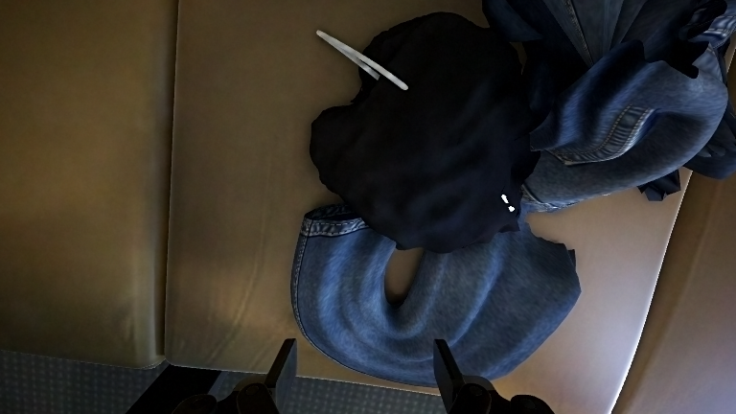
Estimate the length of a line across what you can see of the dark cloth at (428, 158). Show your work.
Real size ≈ 19.7 cm
Endpoints: (393, 26), (453, 250)
Size in pixels = √((453 - 393)² + (250 - 26)²) = 232 px
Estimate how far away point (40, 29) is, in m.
0.263
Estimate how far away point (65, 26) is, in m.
0.265
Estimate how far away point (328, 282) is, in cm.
25.3
